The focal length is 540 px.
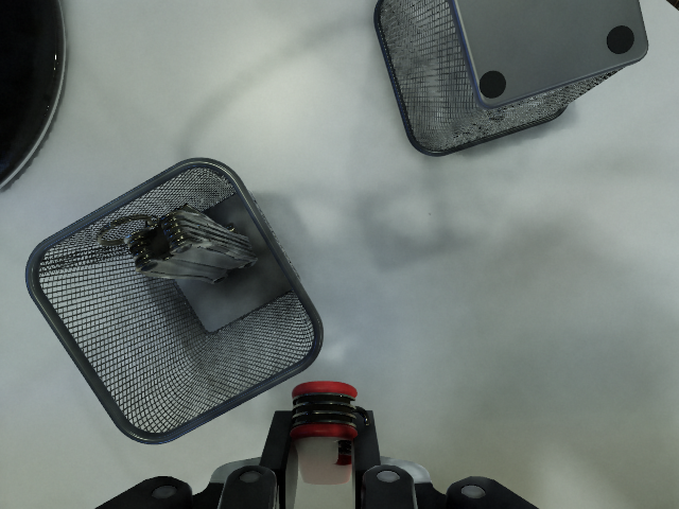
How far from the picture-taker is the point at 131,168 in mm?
320

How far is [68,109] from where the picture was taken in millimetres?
315

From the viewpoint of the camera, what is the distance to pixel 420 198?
0.324 metres

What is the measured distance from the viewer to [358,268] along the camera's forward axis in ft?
1.084

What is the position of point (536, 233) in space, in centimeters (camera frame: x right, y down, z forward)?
(11.9, -1.3, 32.8)

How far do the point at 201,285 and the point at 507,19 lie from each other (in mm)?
221

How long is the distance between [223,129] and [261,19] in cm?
6.6

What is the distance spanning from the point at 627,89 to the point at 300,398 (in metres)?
0.277

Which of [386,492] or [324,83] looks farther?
[324,83]

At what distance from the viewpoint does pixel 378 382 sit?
1.121ft

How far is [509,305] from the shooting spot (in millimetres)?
335

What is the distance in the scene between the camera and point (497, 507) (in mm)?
113

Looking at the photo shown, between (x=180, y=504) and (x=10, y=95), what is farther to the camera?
(x=10, y=95)

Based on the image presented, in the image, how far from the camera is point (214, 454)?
34.8cm

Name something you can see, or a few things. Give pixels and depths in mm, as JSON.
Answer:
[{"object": "gray mesh pen holder", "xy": [201, 295], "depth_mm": 330}, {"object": "red pocket knife", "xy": [328, 409], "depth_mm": 150}]

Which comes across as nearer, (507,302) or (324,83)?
(324,83)

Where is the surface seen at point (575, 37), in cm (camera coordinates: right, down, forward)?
(9.0, -8.2, 20.6)
